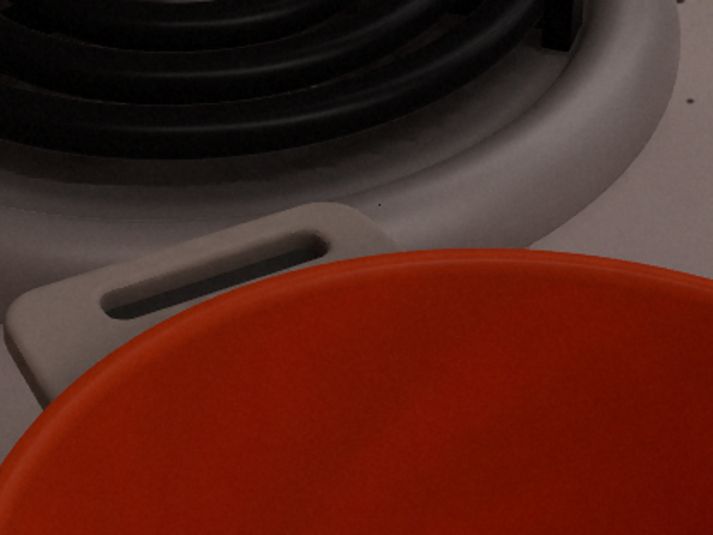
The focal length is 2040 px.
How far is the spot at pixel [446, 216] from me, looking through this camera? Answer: 24.4 cm
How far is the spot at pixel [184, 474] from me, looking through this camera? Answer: 16.7 cm
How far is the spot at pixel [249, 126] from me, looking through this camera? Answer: 24.7 cm
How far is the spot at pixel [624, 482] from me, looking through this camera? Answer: 18.0 cm
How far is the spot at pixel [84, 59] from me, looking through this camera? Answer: 25.7 cm
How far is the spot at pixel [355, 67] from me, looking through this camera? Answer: 26.3 cm
